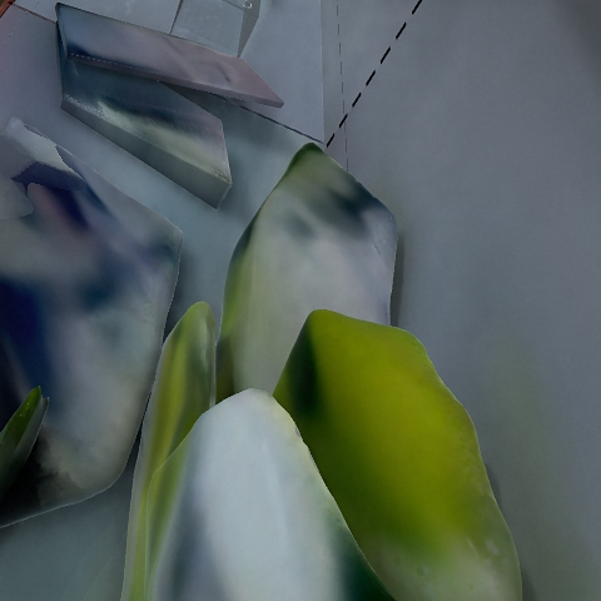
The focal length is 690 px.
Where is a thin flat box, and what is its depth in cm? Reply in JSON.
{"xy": [105, 40], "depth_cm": 55.6}
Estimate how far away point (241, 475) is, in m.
0.240
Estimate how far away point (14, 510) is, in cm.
29.7
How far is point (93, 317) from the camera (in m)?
0.375
